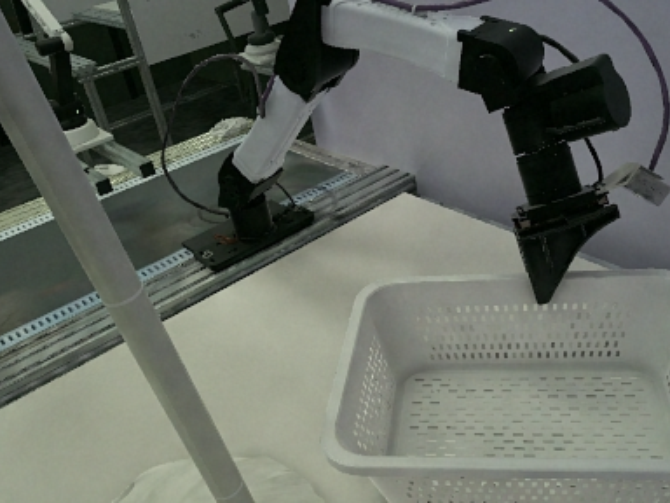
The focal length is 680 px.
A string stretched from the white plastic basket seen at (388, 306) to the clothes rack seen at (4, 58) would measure 52.9 centimetres.
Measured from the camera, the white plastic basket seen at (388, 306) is 75.4 centimetres away.
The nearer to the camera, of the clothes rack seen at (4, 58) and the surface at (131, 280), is the clothes rack seen at (4, 58).
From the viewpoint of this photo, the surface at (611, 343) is 72.0 centimetres away.
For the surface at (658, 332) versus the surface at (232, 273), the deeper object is the surface at (232, 273).
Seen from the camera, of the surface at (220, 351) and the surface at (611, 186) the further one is the surface at (220, 351).
